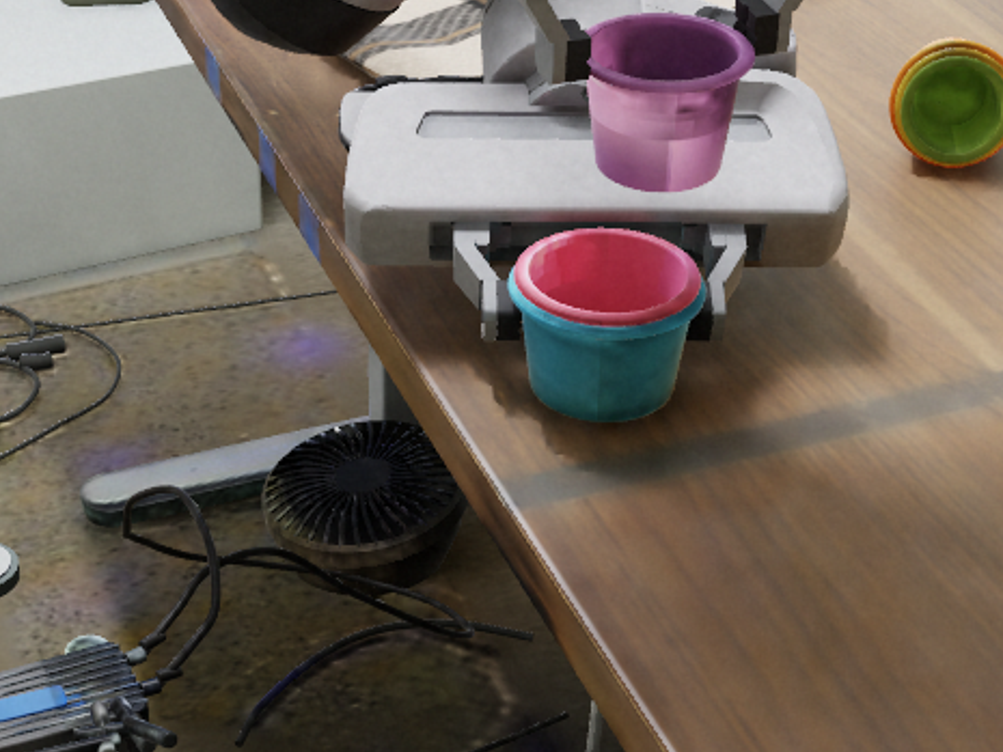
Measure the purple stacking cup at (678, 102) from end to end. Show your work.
Physical span ≈ 5.2 cm
Edges: (589, 102), (735, 102)
Apparent span = 735 - 589 = 146 px
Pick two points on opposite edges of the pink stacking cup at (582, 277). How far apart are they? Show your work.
Physical span ≈ 7.1 cm
Edges: (513, 277), (701, 277)
Apparent span = 701 - 513 = 188 px
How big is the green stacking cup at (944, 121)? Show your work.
Physical span ≈ 5.0 cm
Edges: (916, 149), (995, 71)
Apparent span = √((995 - 916)² + (149 - 71)²) = 111 px
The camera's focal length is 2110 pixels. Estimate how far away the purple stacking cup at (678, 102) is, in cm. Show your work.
Distance = focal length · physical span / apparent span = 2110 · 5.2 / 146 = 75.2 cm
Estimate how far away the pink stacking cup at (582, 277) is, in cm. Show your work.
Distance = focal length · physical span / apparent span = 2110 · 7.1 / 188 = 79.7 cm
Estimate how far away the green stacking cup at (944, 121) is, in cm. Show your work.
Distance = focal length · physical span / apparent span = 2110 · 5.0 / 111 = 95.0 cm
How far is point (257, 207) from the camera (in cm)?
268.5
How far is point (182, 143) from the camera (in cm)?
258.6
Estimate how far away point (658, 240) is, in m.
0.819
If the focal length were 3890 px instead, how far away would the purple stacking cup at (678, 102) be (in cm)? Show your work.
Distance = focal length · physical span / apparent span = 3890 · 5.2 / 146 = 138.5 cm
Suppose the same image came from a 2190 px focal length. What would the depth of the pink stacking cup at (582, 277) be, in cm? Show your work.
Distance = focal length · physical span / apparent span = 2190 · 7.1 / 188 = 82.7 cm
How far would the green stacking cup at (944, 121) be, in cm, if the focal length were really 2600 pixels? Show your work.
Distance = focal length · physical span / apparent span = 2600 · 5.0 / 111 = 117.1 cm
